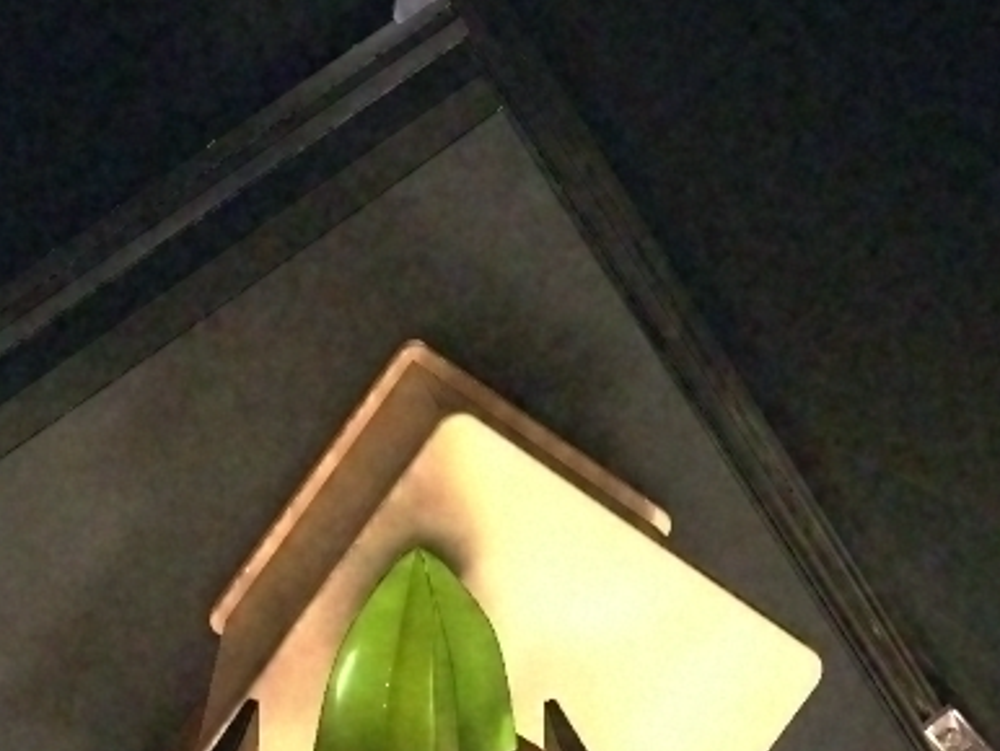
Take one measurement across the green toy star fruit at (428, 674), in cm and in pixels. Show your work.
Actual size ≈ 4.5 cm
Edge pixels: (339, 645), (510, 702)
Size in the image = √((510 - 339)² + (702 - 645)²) = 180 px
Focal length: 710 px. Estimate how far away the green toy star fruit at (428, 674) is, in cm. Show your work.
Distance from the camera = focal length · actual size / size in the image = 710 · 4.5 / 180 = 17.8 cm
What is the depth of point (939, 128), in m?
0.141
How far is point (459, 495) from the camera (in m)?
0.198
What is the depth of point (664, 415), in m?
0.324
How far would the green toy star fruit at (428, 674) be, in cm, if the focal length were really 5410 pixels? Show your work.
Distance from the camera = focal length · actual size / size in the image = 5410 · 4.5 / 180 = 135.2 cm
